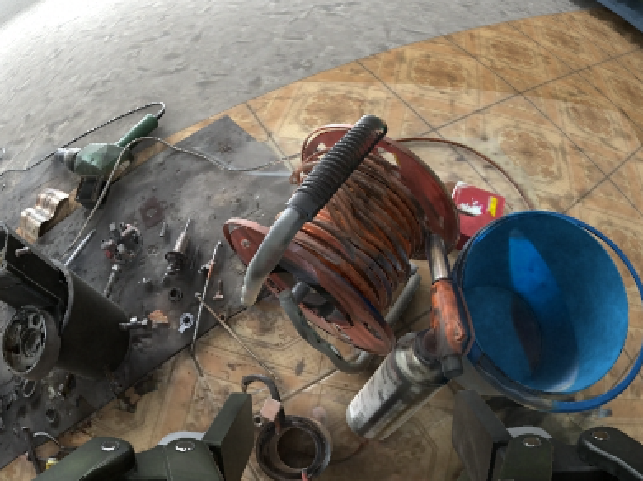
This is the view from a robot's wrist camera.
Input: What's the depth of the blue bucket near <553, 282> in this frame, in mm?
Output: The camera is 460 mm from the blue bucket near <553, 282>.
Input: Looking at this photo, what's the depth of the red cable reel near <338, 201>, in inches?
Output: That's 14.6 in.
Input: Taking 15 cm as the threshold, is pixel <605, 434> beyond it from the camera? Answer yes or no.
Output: No
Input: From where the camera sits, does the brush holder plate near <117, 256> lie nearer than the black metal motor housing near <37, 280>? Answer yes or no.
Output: No
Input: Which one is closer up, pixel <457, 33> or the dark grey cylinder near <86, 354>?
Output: I'd say the dark grey cylinder near <86, 354>.
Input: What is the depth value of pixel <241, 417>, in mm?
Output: The depth is 105 mm.
